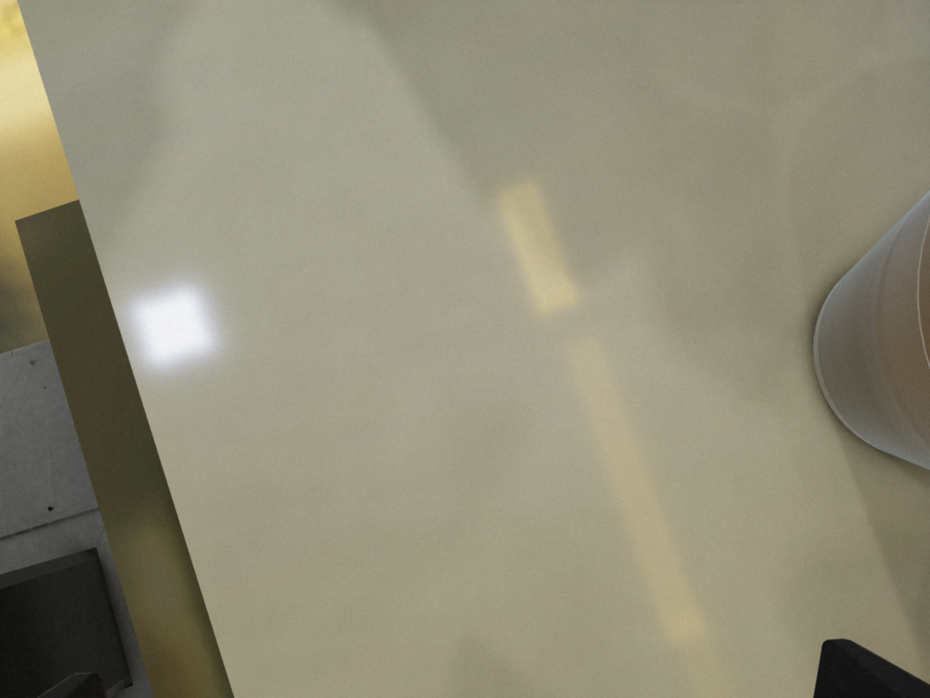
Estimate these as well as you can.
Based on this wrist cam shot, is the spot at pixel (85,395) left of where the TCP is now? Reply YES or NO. YES.
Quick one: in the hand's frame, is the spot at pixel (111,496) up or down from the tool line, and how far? Down by 10.0 cm.
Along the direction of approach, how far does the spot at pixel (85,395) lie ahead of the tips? 23.0 cm.
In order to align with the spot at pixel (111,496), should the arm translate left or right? Left.
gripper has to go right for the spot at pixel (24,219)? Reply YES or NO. NO.
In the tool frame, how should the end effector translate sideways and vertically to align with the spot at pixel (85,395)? Left by 14.4 cm / down by 6.6 cm.
